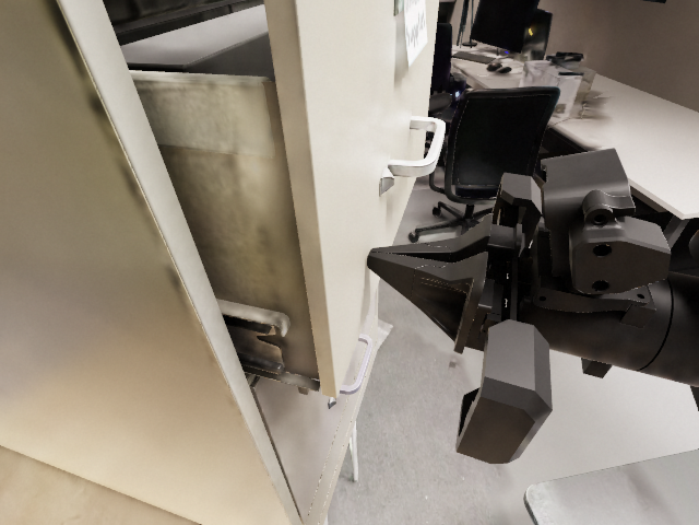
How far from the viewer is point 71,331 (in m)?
0.246

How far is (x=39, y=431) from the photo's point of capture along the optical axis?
485 millimetres

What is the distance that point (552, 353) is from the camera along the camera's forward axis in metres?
1.811

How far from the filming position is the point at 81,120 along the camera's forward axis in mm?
128

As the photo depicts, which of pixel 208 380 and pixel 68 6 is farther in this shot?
pixel 208 380

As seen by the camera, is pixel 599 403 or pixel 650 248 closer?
pixel 650 248

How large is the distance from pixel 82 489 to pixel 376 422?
1.158 m

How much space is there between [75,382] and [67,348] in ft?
0.206

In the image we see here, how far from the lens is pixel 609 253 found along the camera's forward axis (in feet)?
0.477

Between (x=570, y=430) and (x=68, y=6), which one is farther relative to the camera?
(x=570, y=430)

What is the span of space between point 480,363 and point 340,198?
5.917 feet

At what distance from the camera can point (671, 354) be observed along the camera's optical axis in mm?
182

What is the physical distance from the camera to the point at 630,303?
177 millimetres

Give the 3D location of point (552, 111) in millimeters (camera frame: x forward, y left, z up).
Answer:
(1829, -983, 734)

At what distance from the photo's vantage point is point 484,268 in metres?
0.194

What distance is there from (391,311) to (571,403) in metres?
0.912

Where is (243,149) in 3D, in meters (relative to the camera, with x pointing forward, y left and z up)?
(0.145, 0.041, 0.044)
